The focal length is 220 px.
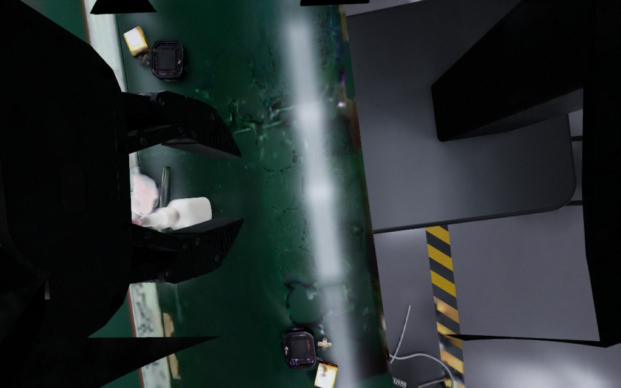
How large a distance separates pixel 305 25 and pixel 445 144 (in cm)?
45.9

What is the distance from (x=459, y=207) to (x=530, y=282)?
2.141 feet

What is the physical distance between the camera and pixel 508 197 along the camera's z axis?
542 millimetres

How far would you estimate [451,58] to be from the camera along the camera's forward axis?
1.773 feet

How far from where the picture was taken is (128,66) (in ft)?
0.908

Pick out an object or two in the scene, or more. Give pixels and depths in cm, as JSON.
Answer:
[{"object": "tweezers", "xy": [167, 179], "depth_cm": 27.0}]

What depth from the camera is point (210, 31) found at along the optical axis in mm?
267

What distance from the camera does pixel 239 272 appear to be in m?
0.275

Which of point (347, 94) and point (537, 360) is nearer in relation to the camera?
point (347, 94)

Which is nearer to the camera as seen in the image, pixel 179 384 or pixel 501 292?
pixel 179 384

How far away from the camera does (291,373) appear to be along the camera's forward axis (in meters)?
0.274

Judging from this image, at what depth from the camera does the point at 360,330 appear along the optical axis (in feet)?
0.870

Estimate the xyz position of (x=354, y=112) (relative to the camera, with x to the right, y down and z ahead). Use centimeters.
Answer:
(5.2, -9.7, 25.7)

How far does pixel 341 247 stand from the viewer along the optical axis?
26.4 centimetres

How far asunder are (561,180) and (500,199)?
0.480ft

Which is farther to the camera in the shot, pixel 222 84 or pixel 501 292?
pixel 501 292

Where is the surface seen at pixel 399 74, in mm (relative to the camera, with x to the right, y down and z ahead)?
(226, -302, 551)

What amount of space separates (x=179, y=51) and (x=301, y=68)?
15.0 cm
